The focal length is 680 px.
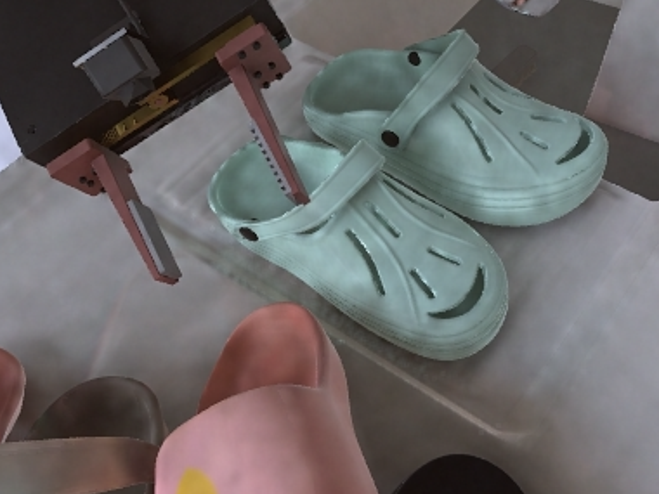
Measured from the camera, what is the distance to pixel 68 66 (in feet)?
1.101

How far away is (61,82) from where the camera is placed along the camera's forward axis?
0.335m

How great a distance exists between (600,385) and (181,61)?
0.961 feet

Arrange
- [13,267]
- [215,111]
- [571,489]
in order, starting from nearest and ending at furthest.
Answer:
[571,489] < [13,267] < [215,111]

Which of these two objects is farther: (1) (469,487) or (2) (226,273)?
(2) (226,273)

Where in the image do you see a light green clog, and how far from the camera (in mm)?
(387,288), 423 mm

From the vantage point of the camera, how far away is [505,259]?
0.488 meters

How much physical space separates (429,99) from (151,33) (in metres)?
0.213

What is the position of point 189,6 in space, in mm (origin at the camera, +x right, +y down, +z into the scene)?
(-65, -111, 324)

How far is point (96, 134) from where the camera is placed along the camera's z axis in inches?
13.58

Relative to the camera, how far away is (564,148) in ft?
1.570

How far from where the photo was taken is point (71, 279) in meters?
0.496

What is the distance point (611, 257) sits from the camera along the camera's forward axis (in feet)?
1.590

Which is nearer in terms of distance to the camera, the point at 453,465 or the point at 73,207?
the point at 453,465

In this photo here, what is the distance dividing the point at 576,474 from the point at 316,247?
0.667ft

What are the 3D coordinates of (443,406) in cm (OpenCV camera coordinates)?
(6.8, 9.6, 39.8)

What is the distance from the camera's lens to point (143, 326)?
0.461 metres

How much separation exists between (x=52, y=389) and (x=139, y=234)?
0.586ft
